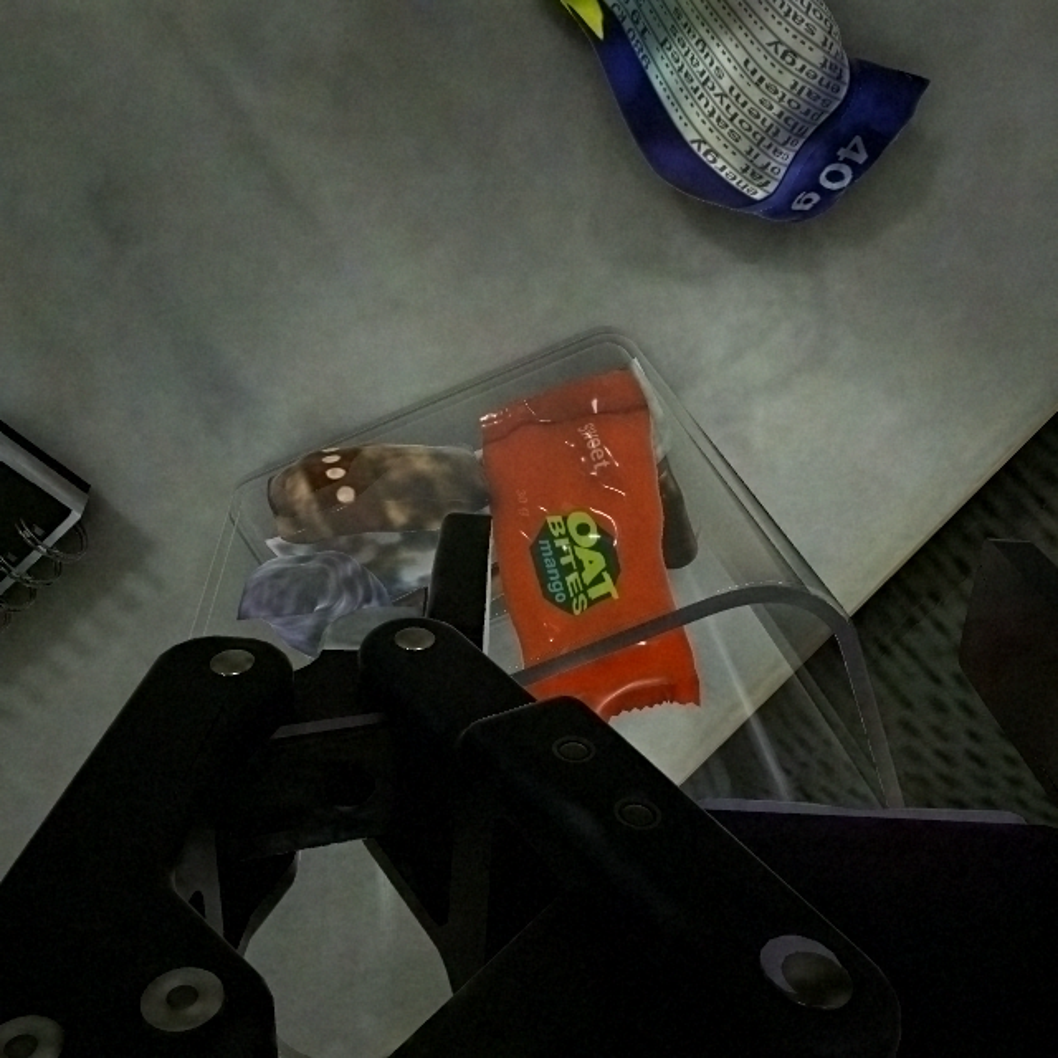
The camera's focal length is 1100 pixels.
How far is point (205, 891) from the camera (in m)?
0.10
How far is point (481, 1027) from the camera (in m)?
0.07
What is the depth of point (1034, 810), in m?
0.59
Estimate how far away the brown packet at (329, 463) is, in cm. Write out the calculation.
Real size ~ 2.6 cm
Edge pixels: (282, 487), (360, 448)
Size in the image = sqrt((360 - 282)**2 + (487 - 448)**2) = 87 px
Distance from the camera = focal length * real size / size in the image = 1100 * 2.6 / 87 = 32.9 cm
